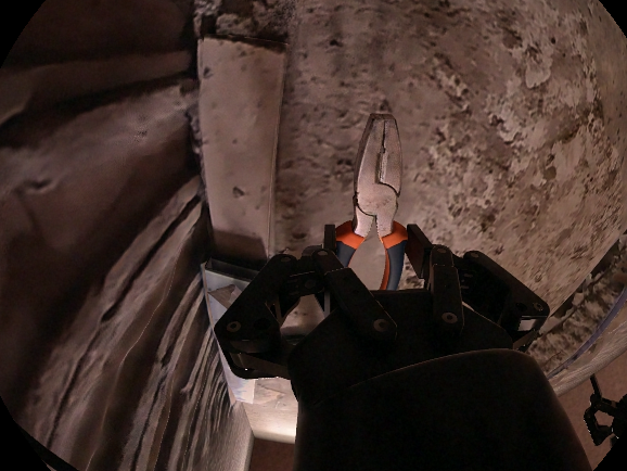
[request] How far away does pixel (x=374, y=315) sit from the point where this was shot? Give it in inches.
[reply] It's 3.1 in away.
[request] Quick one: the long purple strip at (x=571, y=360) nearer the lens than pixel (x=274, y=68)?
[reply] No.
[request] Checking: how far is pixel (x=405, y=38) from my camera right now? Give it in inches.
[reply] The camera is 6.9 in from pixel (x=405, y=38).
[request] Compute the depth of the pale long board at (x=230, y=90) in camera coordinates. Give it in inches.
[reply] 8.6 in, roughly.
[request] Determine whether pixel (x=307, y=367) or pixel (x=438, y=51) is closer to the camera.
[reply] Going with pixel (x=307, y=367).
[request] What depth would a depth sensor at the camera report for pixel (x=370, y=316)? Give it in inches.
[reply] The camera is 3.1 in from pixel (x=370, y=316).
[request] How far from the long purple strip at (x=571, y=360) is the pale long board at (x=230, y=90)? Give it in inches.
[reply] ~64.7 in
